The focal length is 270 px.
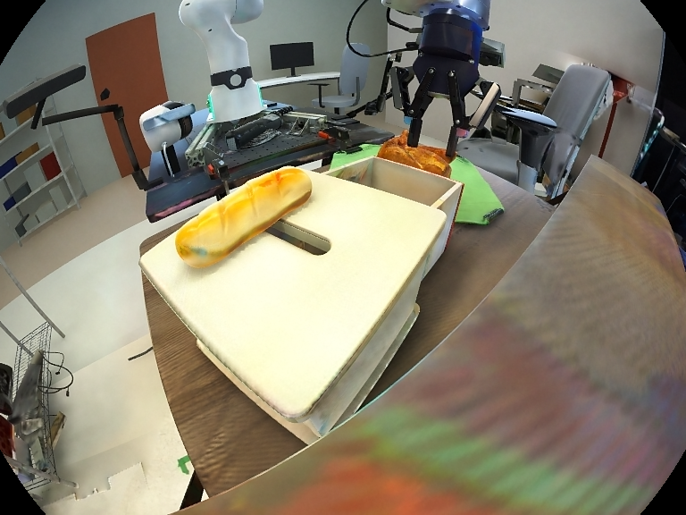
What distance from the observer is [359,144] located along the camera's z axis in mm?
587

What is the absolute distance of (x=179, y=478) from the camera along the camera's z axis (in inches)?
22.39

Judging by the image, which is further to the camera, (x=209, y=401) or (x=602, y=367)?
(x=209, y=401)

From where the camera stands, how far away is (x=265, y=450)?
0.509ft

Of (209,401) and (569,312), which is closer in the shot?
(569,312)

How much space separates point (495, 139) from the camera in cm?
119.3

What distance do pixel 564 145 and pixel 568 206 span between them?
3.505 ft

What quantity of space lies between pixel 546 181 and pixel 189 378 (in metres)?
1.461

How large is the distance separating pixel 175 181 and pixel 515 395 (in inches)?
24.76

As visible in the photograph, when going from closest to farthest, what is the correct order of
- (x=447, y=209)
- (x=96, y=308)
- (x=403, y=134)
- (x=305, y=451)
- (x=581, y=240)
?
(x=305, y=451), (x=581, y=240), (x=447, y=209), (x=403, y=134), (x=96, y=308)

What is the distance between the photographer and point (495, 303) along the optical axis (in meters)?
0.092

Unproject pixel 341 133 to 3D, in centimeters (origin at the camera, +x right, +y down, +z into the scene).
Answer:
(-0.3, -25.7, 52.3)

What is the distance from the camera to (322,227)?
15.8cm

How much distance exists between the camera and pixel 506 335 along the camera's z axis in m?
0.082

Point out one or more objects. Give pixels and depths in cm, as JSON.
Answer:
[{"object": "black cylinder", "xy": [260, 131], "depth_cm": 57.4}, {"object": "yellow bread roll", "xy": [279, 185], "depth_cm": 16.1}, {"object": "wooden box", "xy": [282, 316], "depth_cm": 11.2}]

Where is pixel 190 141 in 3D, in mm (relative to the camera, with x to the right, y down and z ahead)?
(-459, -348, 675)

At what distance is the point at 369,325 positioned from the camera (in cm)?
10.8

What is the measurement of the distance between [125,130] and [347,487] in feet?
2.051
